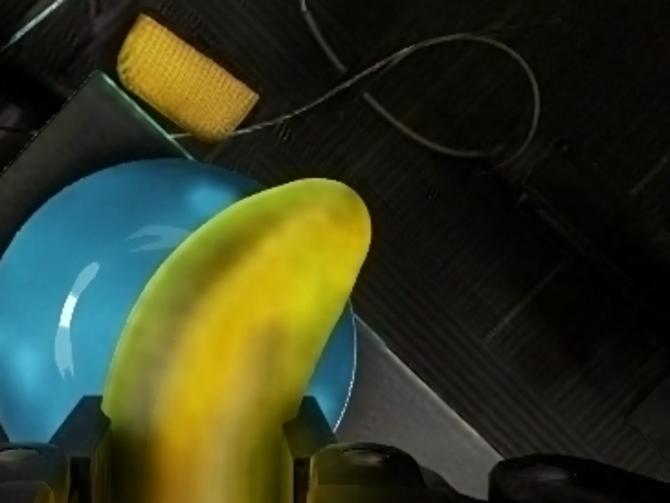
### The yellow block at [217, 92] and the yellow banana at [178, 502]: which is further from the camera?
the yellow block

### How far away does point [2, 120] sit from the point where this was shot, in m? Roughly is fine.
roughly 0.92 m

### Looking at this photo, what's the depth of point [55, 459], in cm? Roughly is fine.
roughly 9 cm

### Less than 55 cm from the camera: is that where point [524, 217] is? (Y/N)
N

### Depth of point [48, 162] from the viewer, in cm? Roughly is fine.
roughly 22 cm

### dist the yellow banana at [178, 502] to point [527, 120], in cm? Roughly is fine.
roughly 96 cm

